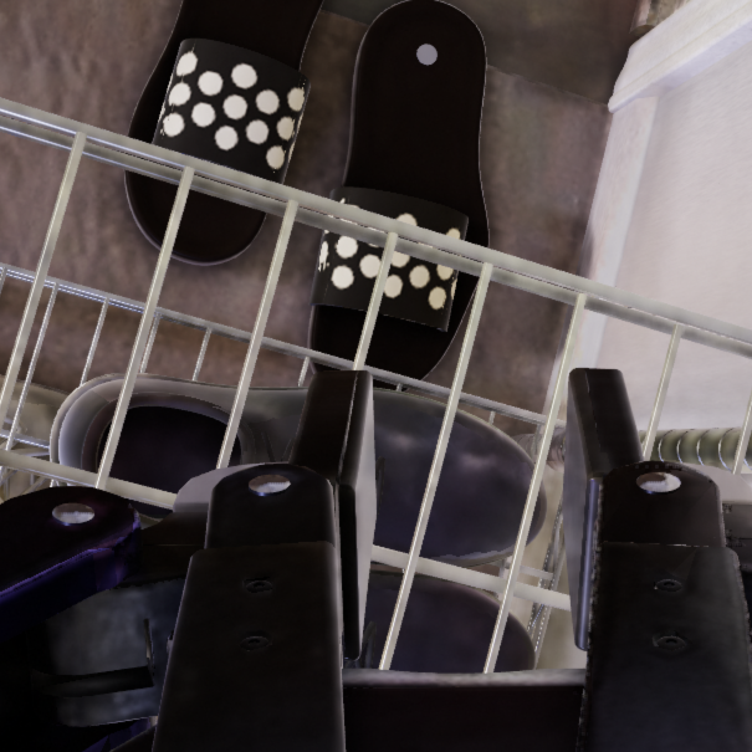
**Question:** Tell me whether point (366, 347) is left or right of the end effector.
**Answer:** Left.

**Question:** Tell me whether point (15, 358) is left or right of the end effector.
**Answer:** Left.

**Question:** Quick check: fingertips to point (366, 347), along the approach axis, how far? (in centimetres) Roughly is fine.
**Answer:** About 21 centimetres.

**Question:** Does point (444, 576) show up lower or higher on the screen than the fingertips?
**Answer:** Lower.

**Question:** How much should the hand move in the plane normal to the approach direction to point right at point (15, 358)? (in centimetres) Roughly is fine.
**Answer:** 12 centimetres to the left, 4 centimetres down.

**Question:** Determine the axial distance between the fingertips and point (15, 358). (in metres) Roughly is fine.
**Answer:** About 0.18 metres.

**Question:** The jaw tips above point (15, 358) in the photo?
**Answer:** No.

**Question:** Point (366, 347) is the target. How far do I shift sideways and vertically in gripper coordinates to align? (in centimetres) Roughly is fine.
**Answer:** 3 centimetres to the left, 5 centimetres down.

